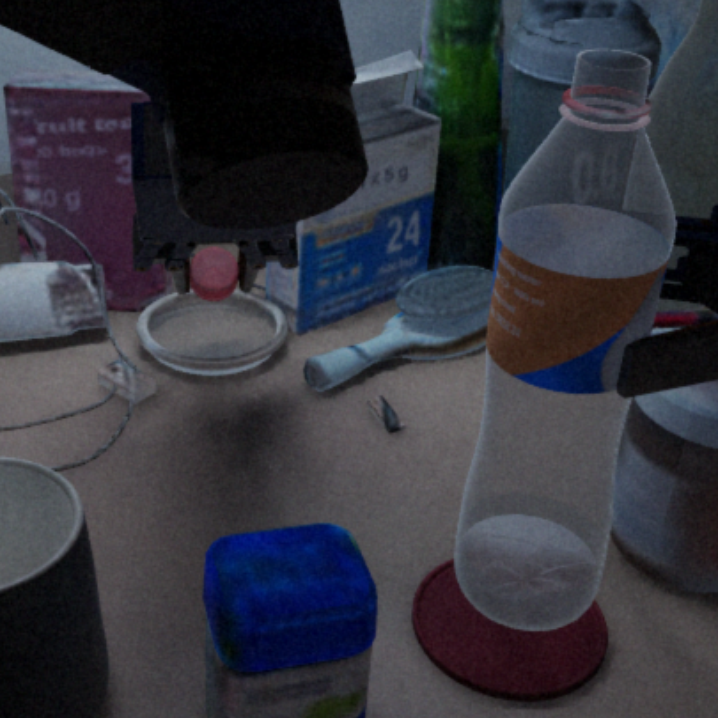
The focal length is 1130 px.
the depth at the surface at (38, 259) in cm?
75.2
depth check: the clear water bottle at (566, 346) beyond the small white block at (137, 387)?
no
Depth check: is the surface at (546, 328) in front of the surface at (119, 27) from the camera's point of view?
no
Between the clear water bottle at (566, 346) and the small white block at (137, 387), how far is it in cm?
33.4
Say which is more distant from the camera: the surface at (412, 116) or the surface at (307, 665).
surface at (412, 116)
